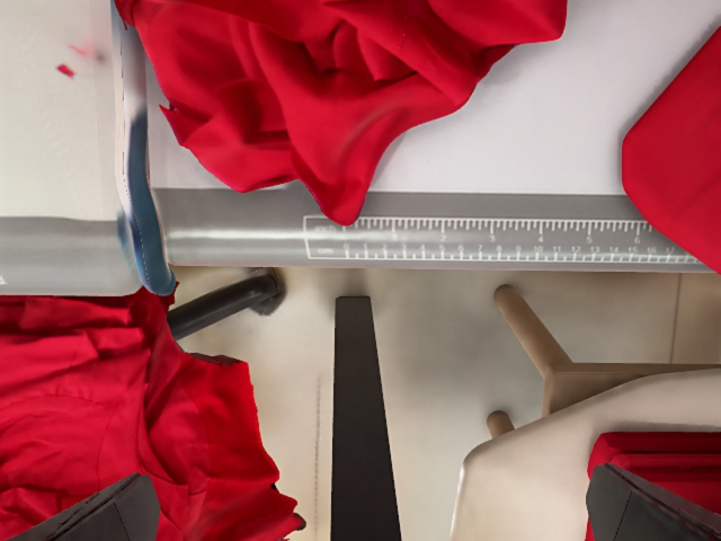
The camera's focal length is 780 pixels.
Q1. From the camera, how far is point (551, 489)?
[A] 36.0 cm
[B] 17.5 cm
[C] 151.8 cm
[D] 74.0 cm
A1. [D] 74.0 cm

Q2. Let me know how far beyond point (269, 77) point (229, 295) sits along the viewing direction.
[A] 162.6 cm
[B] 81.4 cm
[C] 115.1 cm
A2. [B] 81.4 cm

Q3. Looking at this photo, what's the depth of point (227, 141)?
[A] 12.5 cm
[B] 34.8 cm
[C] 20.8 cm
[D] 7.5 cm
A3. [B] 34.8 cm

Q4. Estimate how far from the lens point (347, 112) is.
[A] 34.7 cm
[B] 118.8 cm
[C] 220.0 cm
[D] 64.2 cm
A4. [A] 34.7 cm

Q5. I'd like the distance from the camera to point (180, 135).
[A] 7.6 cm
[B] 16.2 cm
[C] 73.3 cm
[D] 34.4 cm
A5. [D] 34.4 cm

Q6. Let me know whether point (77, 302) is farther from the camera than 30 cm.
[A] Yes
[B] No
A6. [A] Yes

